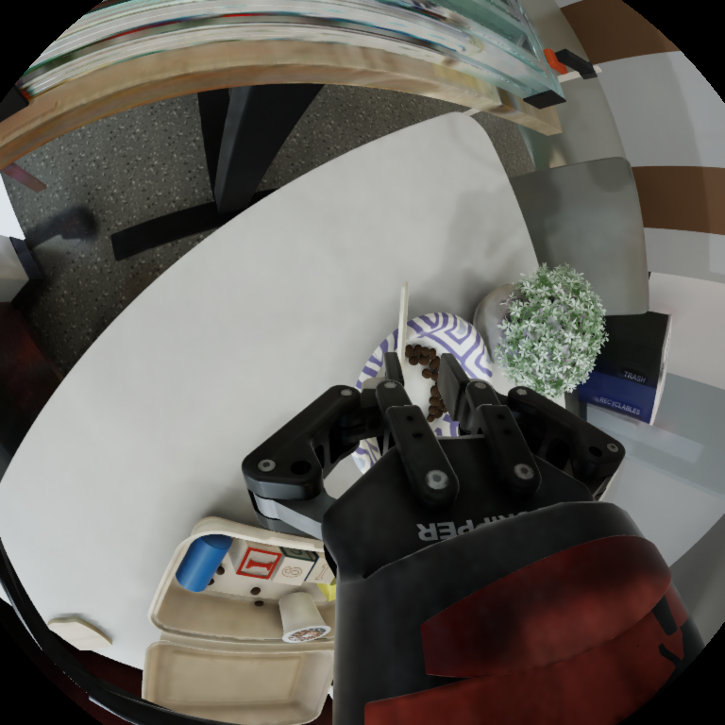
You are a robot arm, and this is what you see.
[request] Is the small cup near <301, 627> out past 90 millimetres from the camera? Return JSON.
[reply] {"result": true}
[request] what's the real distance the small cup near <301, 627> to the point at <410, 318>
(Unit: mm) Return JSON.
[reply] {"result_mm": 306}
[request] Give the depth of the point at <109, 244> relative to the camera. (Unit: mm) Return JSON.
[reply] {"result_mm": 610}
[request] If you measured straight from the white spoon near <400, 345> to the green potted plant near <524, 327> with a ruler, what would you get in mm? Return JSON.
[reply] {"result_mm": 104}
